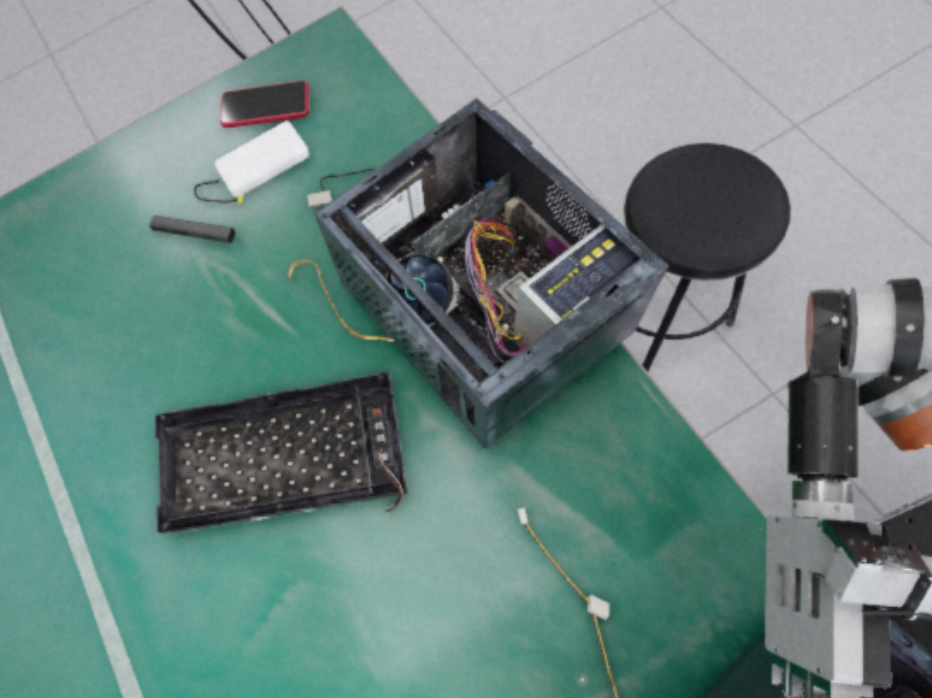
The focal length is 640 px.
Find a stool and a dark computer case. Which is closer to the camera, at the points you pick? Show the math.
Stool: at (738, 202), depth ~ 128.8 cm
Dark computer case: at (521, 336), depth ~ 87.3 cm
Depths: 87.3 < 128.8
Answer: dark computer case
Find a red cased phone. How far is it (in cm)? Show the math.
Location: (260, 109)
Edges: (220, 110), (308, 98)
Apparent size = sqrt((308 - 220)**2 + (110 - 98)**2) = 89 px
Real size ~ 16.1 cm
Distance = focal length * real size / apparent size = 640 * 16.1 / 89 = 115.8 cm
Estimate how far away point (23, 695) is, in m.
0.868
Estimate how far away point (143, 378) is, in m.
1.005
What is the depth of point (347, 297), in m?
1.003
